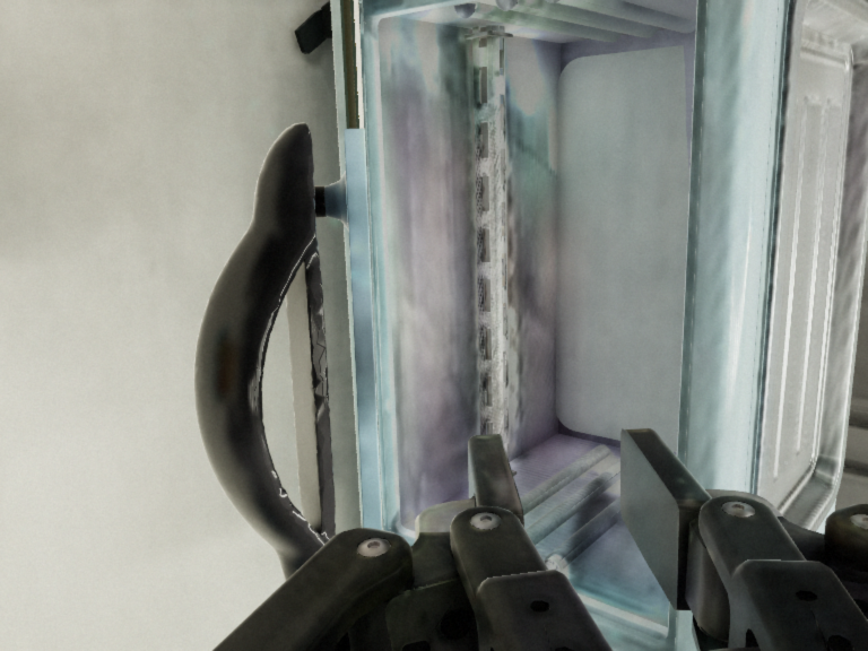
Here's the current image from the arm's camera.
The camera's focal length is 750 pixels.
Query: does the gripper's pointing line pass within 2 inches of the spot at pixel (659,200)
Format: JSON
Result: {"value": false}
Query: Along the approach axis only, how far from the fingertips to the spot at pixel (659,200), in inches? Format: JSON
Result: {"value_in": 10.3}
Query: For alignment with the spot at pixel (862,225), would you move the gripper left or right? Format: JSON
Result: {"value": "right"}
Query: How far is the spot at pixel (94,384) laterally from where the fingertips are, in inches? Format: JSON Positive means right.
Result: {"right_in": -6.0}
